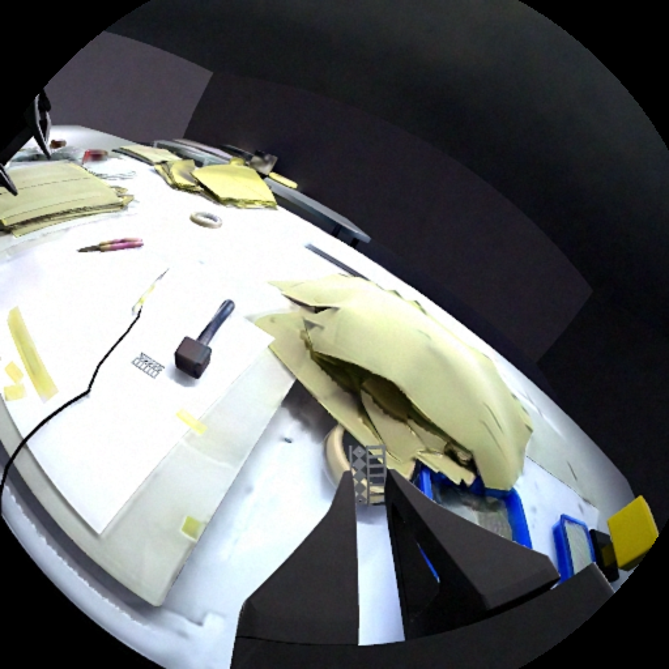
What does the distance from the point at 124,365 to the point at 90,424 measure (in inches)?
2.52

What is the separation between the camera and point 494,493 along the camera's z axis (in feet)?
0.92

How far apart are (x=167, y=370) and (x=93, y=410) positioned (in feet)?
0.26

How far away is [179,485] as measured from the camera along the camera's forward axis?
13.6 centimetres

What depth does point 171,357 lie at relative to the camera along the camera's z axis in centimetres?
21.0

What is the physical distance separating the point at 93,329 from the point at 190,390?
0.389ft

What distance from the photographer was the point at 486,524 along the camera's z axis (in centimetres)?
23.7

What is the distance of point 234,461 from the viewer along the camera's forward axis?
173 mm

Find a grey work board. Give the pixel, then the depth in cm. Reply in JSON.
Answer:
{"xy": [152, 523], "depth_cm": 10.5}

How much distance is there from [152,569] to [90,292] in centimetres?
27.1

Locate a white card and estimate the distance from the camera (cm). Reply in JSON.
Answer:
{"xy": [58, 344], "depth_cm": 13.9}

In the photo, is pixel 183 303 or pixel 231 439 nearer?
pixel 231 439

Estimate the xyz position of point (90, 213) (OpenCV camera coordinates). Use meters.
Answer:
(-0.491, -0.244, 0.326)

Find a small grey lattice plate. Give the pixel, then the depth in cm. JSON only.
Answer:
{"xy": [358, 474], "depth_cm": 10.2}

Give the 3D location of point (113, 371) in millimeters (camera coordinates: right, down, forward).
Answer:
(-184, 31, 163)

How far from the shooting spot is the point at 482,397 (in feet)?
1.21

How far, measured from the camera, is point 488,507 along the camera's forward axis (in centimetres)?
26.3

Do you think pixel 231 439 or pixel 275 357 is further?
pixel 275 357

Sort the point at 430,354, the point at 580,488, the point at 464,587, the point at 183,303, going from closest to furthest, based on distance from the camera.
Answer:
1. the point at 464,587
2. the point at 183,303
3. the point at 430,354
4. the point at 580,488

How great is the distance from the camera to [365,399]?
280 mm

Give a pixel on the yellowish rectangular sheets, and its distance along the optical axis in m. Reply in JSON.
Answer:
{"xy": [86, 182], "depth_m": 0.380}
